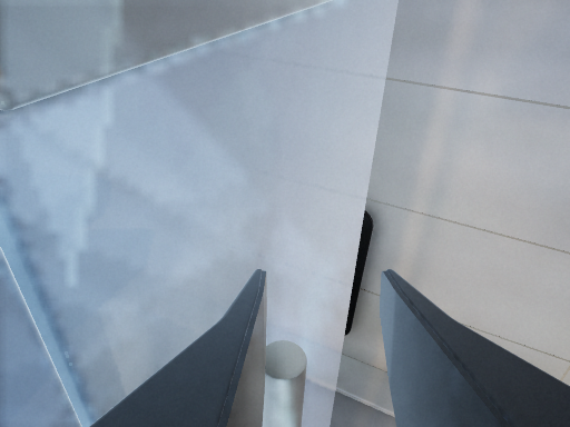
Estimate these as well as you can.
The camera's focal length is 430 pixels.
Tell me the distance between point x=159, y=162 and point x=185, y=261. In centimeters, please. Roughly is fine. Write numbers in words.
three centimetres
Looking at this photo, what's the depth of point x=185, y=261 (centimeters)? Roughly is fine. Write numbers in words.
eleven centimetres
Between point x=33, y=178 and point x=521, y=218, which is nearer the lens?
point x=33, y=178
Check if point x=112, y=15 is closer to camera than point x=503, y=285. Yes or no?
yes
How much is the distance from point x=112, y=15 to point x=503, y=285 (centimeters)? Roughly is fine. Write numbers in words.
seventy-one centimetres
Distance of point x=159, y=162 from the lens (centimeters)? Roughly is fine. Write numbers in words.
nine centimetres
